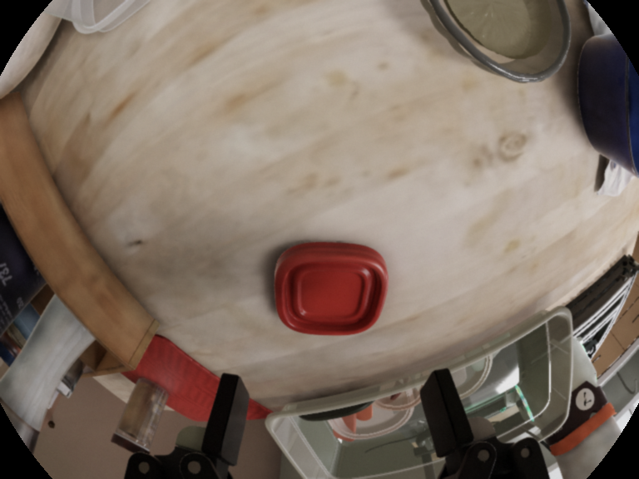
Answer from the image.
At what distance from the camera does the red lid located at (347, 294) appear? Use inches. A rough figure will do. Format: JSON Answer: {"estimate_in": 6}
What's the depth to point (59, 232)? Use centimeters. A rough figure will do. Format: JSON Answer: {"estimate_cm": 11}
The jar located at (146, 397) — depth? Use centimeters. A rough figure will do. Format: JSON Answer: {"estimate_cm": 21}
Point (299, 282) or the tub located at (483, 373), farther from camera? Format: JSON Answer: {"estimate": "tub located at (483, 373)"}
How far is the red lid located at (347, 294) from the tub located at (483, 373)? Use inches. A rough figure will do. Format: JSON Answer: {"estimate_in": 11}
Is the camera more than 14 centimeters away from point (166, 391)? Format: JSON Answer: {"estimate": true}
